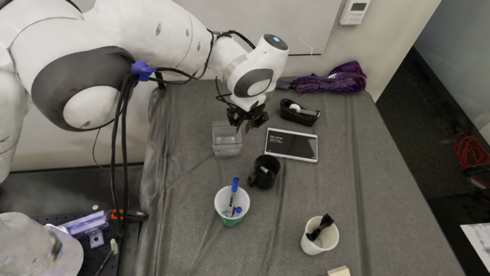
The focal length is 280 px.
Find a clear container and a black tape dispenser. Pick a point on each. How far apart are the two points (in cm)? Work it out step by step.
Clear container: pixel (226, 130), depth ≈ 99.6 cm
Black tape dispenser: pixel (311, 117), depth ≈ 106.7 cm
Offset across the image ≈ 32.5 cm
Depth offset = 106.7 − 99.6 = 7.1 cm
Distance = √(offset across the image² + depth offset²) = √(32.5² + 7.1²) = 33.3 cm
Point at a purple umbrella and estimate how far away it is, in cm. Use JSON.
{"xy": [342, 76], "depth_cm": 117.3}
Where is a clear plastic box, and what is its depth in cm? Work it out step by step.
Location: (220, 152)
Opposite edges: (213, 150), (240, 150)
Apparent size = 240 − 213 = 27 px
True size ≈ 9.1 cm
Depth = focal length × true size ÷ apparent size = 280 × 9.1 ÷ 27 = 94.4 cm
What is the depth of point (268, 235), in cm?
83.9
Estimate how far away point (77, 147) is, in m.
1.483
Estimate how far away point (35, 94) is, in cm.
29.9
